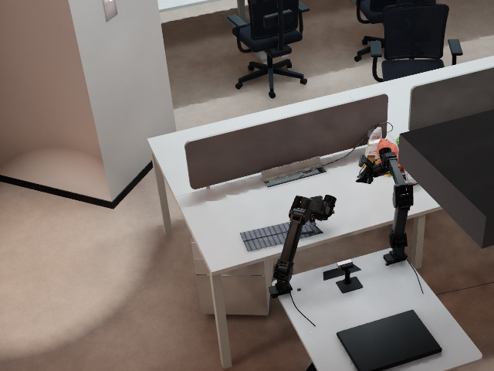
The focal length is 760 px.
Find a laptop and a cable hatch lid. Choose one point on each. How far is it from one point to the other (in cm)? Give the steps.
Laptop: pixel (400, 343), depth ≈ 328.7 cm
Cable hatch lid: pixel (292, 171), depth ≈ 445.9 cm
Offset in the image plane ≈ 86.6 cm
Depth offset = 445.9 - 328.7 = 117.2 cm
Straight-line distance = √(offset in the image plane² + depth offset²) = √(86.6² + 117.2²) = 145.7 cm
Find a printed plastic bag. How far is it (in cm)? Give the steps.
Position in the image: (372, 151)
Edges: (372, 157), (375, 129)
Span in the image = √((375 - 372)² + (157 - 129)²) = 28 px
Actual span ≈ 16.7 cm
Depth = focal length × actual span / span in the image = 760 × 16.7 / 28 = 453.3 cm
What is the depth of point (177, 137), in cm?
487.0
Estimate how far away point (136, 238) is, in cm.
526.2
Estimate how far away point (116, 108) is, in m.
5.360
